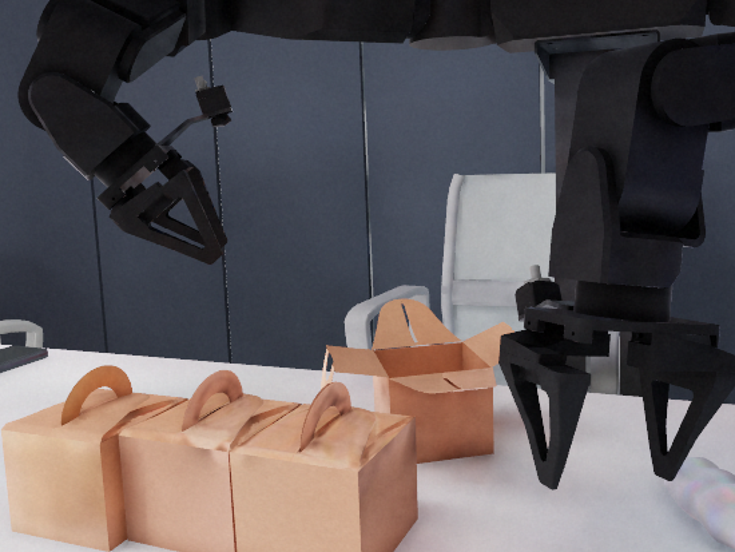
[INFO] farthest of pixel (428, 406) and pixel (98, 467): Pixel (428, 406).
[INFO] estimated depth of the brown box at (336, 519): 446 mm.
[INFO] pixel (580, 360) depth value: 1013 mm.
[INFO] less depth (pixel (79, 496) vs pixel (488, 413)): Pixel (79, 496).
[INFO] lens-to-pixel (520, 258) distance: 1880 mm.
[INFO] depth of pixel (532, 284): 483 mm.
